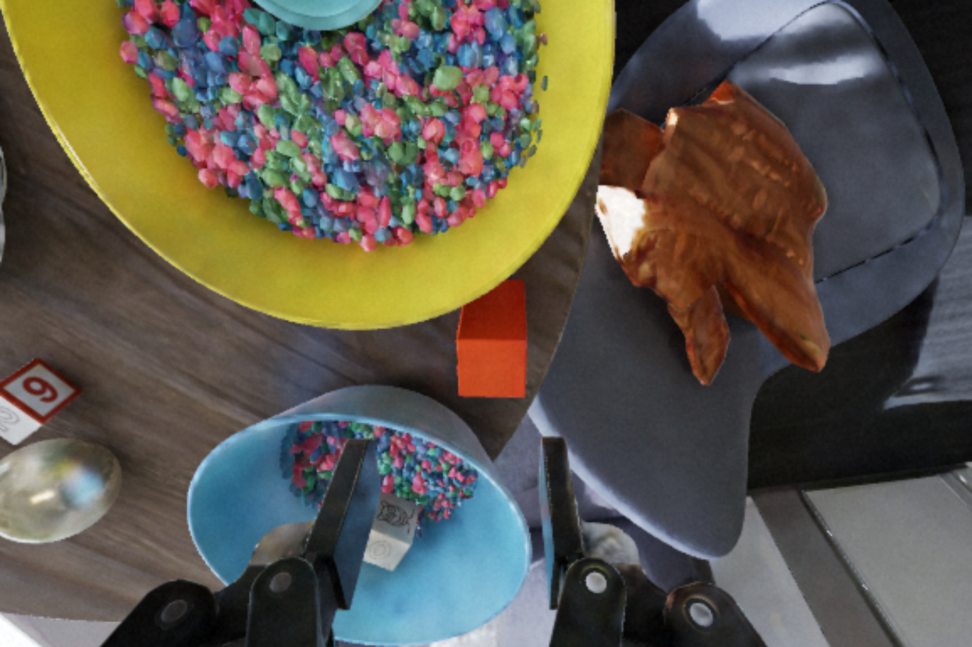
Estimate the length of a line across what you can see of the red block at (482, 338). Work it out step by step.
True size ~ 2.8 cm
Edges: (456, 338), (527, 338)
Apparent size = 527 - 456 = 71 px
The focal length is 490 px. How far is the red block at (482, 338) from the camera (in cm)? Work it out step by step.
Depth = focal length * true size / apparent size = 490 * 2.8 / 71 = 19.3 cm
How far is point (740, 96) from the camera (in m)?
0.738
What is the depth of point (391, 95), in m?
0.175
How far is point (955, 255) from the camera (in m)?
1.290
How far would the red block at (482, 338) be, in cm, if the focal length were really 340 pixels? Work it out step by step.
Depth = focal length * true size / apparent size = 340 * 2.8 / 71 = 13.4 cm
